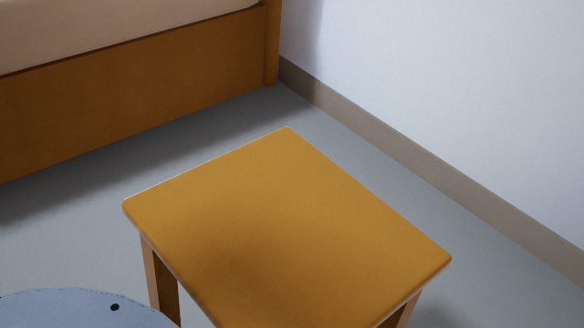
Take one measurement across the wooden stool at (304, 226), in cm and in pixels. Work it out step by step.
Real size: about 37.5 cm
Edge pixels: (134, 226), (414, 226)
Size in the image = 414 - 134 = 280 px
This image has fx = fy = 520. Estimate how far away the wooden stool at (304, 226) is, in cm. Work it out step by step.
Distance from the camera = focal length * real size / size in the image = 520 * 37.5 / 280 = 69.6 cm
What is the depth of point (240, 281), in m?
0.61
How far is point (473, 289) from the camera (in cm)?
125.9
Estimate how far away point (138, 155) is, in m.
1.49
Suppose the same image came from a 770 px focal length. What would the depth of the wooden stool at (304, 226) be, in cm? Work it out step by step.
Distance from the camera = focal length * real size / size in the image = 770 * 37.5 / 280 = 103.1 cm
